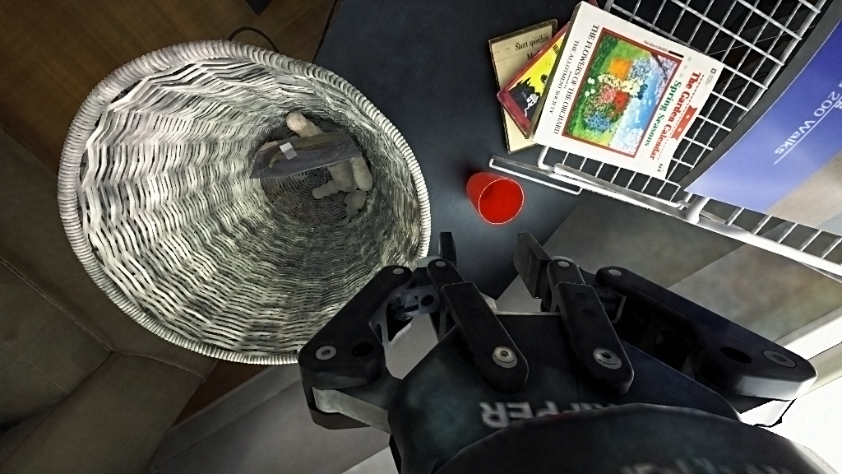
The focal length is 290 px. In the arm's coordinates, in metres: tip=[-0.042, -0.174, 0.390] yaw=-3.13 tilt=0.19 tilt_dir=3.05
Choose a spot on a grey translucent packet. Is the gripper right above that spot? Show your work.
Grey translucent packet: pixel (290, 155)
Going straight down, the gripper lands at: (408, 154)
Offset right in the picture: about -0.177 m
Offset up in the picture: about 0.013 m
Picture right, in the arm's axes = (cos(yaw), sin(yaw)) = (cos(-3.13), sin(-3.13)) = (-1.000, -0.012)
Picture up, in the arm's axes = (-sin(yaw), cos(yaw)) = (0.012, -1.000)
Move = offset right * picture right + offset up * picture up = -0.177 * (-1.000, -0.012) + 0.013 * (0.012, -1.000) = (0.177, -0.011) m
New position = tip + move = (-0.042, -0.174) + (0.177, -0.011) = (0.135, -0.185) m
Distance to move = sqrt(0.177^2 + (-0.011)^2) = 0.177 m
Lined up (within 0.02 m)? 0.177 >= 0.02, so no
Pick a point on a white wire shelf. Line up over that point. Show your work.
White wire shelf: pixel (788, 251)
Going straight down, the gripper lands at: (408, 154)
Offset right in the picture: about 0.192 m
Offset up in the picture: about -0.008 m
Picture right, in the arm's axes = (cos(yaw), sin(yaw)) = (cos(-3.13), sin(-3.13)) = (-1.000, -0.012)
Picture up, in the arm's axes = (-sin(yaw), cos(yaw)) = (0.012, -1.000)
Move = offset right * picture right + offset up * picture up = 0.192 * (-1.000, -0.012) + (-0.008) * (0.012, -1.000) = (-0.192, 0.006) m
New position = tip + move = (-0.042, -0.174) + (-0.192, 0.006) = (-0.234, -0.168) m
Distance to move = sqrt((-0.192)^2 + 0.006^2) = 0.192 m
Lined up already (within 0.02 m)? 0.192 >= 0.02, so no
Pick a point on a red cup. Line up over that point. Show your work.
Red cup: pixel (492, 188)
Going straight down, the gripper lands at: (408, 154)
Offset right in the picture: about 0.159 m
Offset up in the picture: about -0.068 m
Picture right, in the arm's axes = (cos(yaw), sin(yaw)) = (cos(-3.13), sin(-3.13)) = (-1.000, -0.012)
Picture up, in the arm's axes = (-sin(yaw), cos(yaw)) = (0.012, -1.000)
Move = offset right * picture right + offset up * picture up = 0.159 * (-1.000, -0.012) + (-0.068) * (0.012, -1.000) = (-0.160, 0.066) m
New position = tip + move = (-0.042, -0.174) + (-0.160, 0.066) = (-0.202, -0.108) m
Distance to move = sqrt((-0.160)^2 + 0.066^2) = 0.173 m
Lined up already (within 0.02 m)? 0.173 >= 0.02, so no
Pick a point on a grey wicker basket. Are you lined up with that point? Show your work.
Grey wicker basket: pixel (234, 84)
Going straight down, the gripper lands at: (408, 154)
Offset right in the picture: about -0.168 m
Offset up in the picture: about 0.093 m
Picture right, in the arm's axes = (cos(yaw), sin(yaw)) = (cos(-3.13), sin(-3.13)) = (-1.000, -0.012)
Picture up, in the arm's axes = (-sin(yaw), cos(yaw)) = (0.012, -1.000)
Move = offset right * picture right + offset up * picture up = -0.168 * (-1.000, -0.012) + 0.093 * (0.012, -1.000) = (0.169, -0.091) m
New position = tip + move = (-0.042, -0.174) + (0.169, -0.091) = (0.127, -0.265) m
Distance to move = sqrt(0.169^2 + (-0.091)^2) = 0.192 m
Lined up (within 0.02 m)? 0.192 >= 0.02, so no
